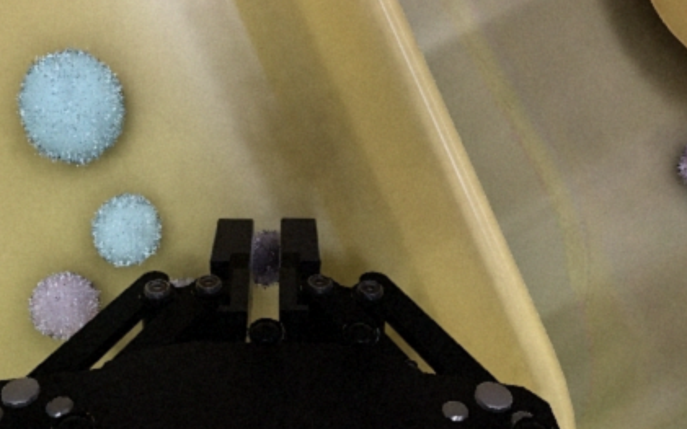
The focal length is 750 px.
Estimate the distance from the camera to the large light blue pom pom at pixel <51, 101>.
17.6 cm

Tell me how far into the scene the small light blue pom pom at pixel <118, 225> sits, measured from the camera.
18.7 cm

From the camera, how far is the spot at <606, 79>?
21.6 cm

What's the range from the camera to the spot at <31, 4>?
19.9 cm

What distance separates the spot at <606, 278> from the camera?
21.8 cm

